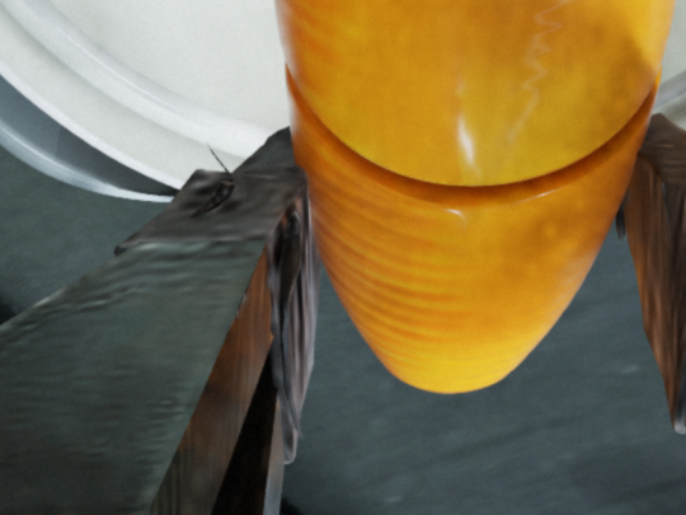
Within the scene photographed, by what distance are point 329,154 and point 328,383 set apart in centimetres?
20.1

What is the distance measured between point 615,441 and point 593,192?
225 millimetres

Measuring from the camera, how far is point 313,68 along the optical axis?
0.123m

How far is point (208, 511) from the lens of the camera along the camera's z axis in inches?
3.82

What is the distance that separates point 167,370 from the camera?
0.096 m

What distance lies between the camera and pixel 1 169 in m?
0.277

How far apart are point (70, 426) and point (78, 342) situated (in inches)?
0.52

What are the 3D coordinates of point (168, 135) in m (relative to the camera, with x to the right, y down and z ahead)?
(-0.023, -0.016, 0.198)

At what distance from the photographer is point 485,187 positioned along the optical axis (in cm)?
12.5

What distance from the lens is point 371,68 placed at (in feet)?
0.388

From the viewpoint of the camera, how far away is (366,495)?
1.181ft

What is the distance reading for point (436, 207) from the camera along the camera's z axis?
0.411 ft

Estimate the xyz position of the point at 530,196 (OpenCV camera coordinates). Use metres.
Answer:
(0.016, -0.005, 0.125)

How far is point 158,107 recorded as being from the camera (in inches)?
7.74

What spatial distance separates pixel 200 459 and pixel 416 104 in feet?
0.125

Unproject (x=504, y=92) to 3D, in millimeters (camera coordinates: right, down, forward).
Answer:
(13, -13, 117)

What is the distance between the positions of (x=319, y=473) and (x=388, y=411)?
29 millimetres
